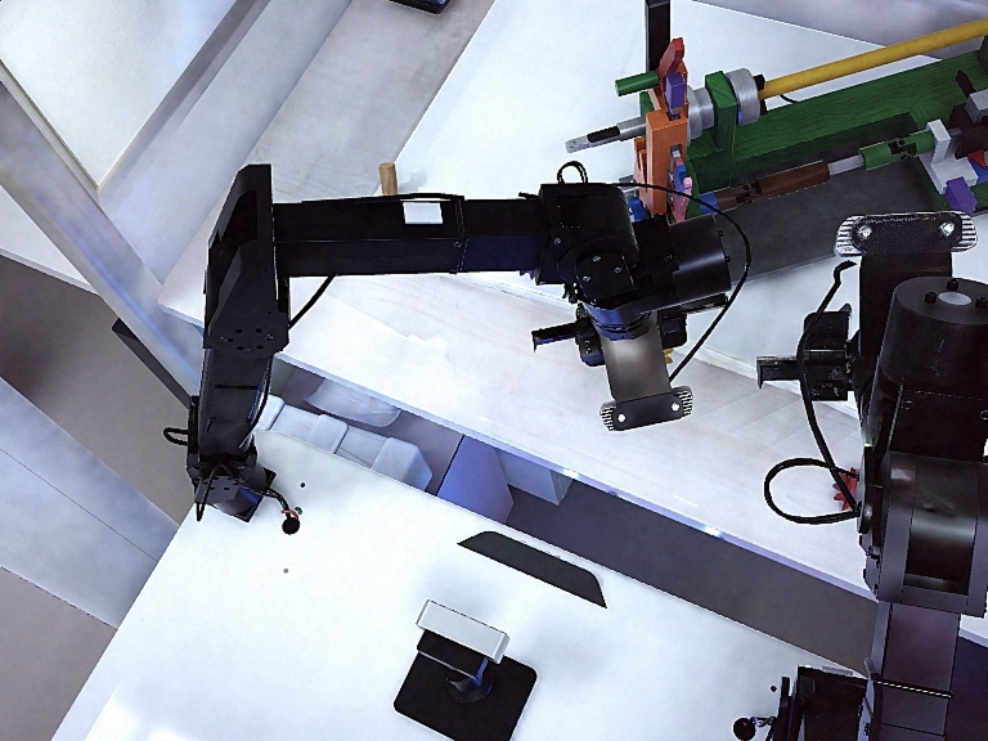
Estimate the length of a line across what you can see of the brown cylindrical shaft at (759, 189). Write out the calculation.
Actual span ≈ 10.9 cm
Opposite edges: (716, 202), (829, 169)
Apparent span = √((829 - 716)² + (202 - 169)²) = 118 px
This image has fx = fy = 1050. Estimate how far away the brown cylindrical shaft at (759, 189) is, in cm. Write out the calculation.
Depth = focal length × actual span / apparent span = 1050 × 10.9 / 118 = 97.0 cm
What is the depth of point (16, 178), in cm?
98.5
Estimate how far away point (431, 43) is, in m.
1.346
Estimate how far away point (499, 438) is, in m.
1.084
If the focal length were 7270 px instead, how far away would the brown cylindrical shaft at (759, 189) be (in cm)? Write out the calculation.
Depth = focal length × actual span / apparent span = 7270 × 10.9 / 118 = 671.6 cm
